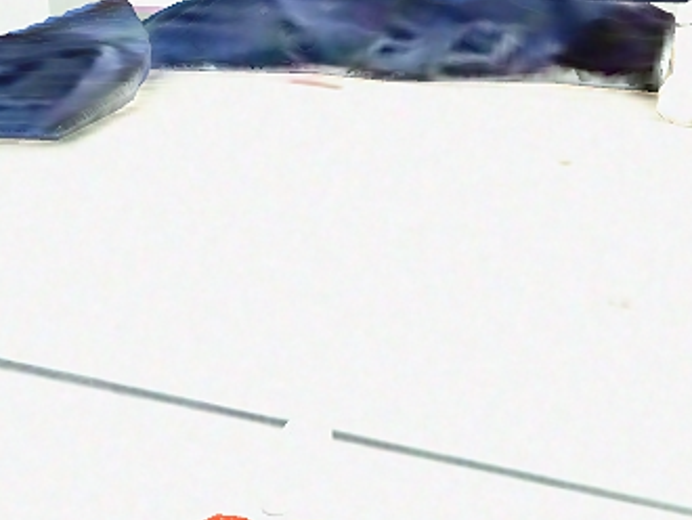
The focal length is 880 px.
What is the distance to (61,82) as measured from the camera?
3.340ft

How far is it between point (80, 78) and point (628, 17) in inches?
35.54

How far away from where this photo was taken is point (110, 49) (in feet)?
3.90

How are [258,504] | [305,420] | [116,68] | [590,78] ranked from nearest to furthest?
[258,504]
[305,420]
[116,68]
[590,78]

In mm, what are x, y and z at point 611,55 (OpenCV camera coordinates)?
(410, -316, 1347)

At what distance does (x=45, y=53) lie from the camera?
1.13m

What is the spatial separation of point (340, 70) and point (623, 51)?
439mm

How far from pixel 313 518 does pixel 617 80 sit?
1.16 meters

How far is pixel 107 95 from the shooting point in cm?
99.5

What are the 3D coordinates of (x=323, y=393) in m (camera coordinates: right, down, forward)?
(-0.008, 0.050, 0.333)

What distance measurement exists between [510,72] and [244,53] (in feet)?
1.36

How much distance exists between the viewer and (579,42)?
1370 millimetres

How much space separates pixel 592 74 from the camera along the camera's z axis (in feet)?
4.31

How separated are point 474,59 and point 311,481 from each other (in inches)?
44.36

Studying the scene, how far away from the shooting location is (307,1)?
145.6cm

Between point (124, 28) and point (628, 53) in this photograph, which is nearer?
point (628, 53)

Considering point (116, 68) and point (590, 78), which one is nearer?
point (116, 68)

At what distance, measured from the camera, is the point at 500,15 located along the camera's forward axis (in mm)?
1405

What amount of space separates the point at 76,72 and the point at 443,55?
0.55 meters

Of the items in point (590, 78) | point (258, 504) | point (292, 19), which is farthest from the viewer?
point (292, 19)

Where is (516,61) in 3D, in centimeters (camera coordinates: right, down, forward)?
(26.0, -30.2, 133.0)

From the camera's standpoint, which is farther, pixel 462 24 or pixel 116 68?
pixel 462 24

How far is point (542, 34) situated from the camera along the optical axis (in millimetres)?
1384
